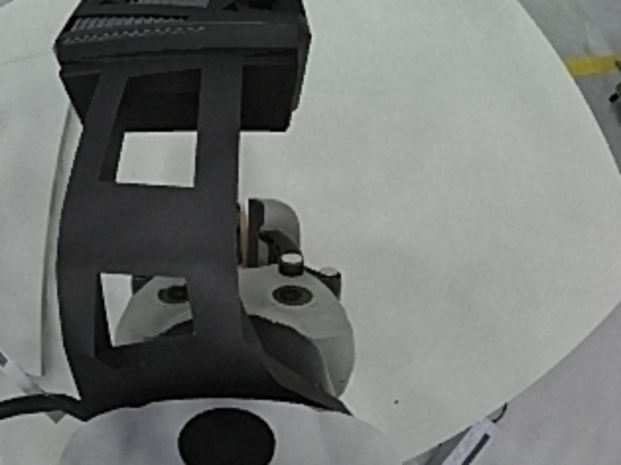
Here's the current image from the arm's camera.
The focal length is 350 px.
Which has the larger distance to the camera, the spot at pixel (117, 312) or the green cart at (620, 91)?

As for the spot at pixel (117, 312) and the green cart at (620, 91), the farther away is the green cart at (620, 91).

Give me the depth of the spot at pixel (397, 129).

Looking through the camera, the spot at pixel (397, 129) is about 281 mm away.

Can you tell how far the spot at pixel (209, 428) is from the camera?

The camera sees the spot at pixel (209, 428) at a depth of 43 mm.

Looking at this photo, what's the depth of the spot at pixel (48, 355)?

Looking through the camera, the spot at pixel (48, 355) is about 203 mm away.

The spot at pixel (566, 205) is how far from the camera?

The spot at pixel (566, 205) is at a depth of 296 mm.

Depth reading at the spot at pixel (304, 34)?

The camera is separated from the spot at pixel (304, 34) by 72 mm.

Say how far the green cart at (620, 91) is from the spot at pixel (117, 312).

The estimated distance from the spot at pixel (117, 312) to the green cart at (620, 91) is 1980 mm.

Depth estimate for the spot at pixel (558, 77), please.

The picture puts the spot at pixel (558, 77) at a depth of 337 mm.

